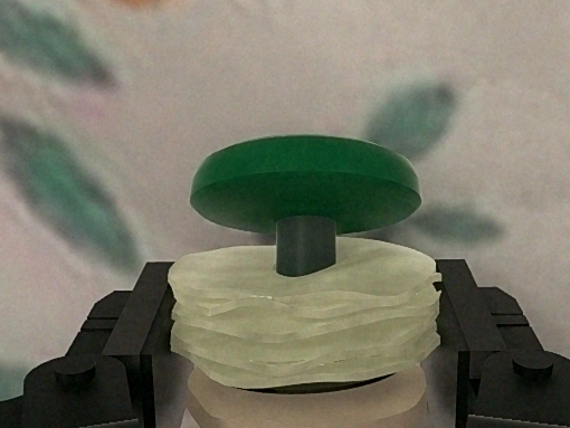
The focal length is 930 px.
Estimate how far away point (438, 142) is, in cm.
20.7
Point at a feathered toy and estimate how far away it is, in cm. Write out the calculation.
Location: (290, 350)
Endpoints: (172, 316), (437, 316)
Size in the image = 437 - 172 = 265 px
Real size ≈ 3.8 cm
Distance from the camera = focal length · real size / size in the image = 930 · 3.8 / 265 = 13.3 cm
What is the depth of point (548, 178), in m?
0.207
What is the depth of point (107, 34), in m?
0.207
